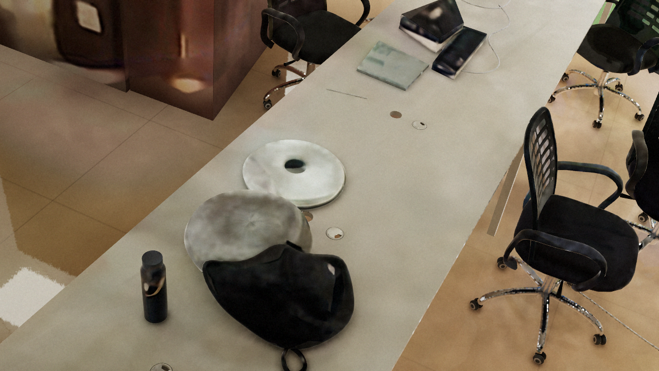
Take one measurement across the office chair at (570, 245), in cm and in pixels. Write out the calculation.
Real size ~ 49.7 cm
Edge pixels: (515, 227), (635, 266)
Size in the image = sqrt((635 - 515)**2 + (266 - 227)**2) = 126 px
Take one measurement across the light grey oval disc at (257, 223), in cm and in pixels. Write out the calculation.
Real size ~ 40.4 cm
Edge pixels: (184, 237), (304, 215)
Size in the image = sqrt((304 - 184)**2 + (237 - 215)**2) = 122 px
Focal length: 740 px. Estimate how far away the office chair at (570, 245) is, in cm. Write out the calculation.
Distance = focal length * real size / size in the image = 740 * 49.7 / 126 = 291.9 cm
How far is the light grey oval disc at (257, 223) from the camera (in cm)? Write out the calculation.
Distance = focal length * real size / size in the image = 740 * 40.4 / 122 = 245.0 cm
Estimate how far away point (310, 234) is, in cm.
245.7
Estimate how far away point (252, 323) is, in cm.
219.8
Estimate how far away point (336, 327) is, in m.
2.24
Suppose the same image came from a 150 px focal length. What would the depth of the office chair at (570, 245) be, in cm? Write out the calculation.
Distance = focal length * real size / size in the image = 150 * 49.7 / 126 = 59.2 cm
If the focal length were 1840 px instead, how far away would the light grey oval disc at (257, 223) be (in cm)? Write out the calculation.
Distance = focal length * real size / size in the image = 1840 * 40.4 / 122 = 609.3 cm
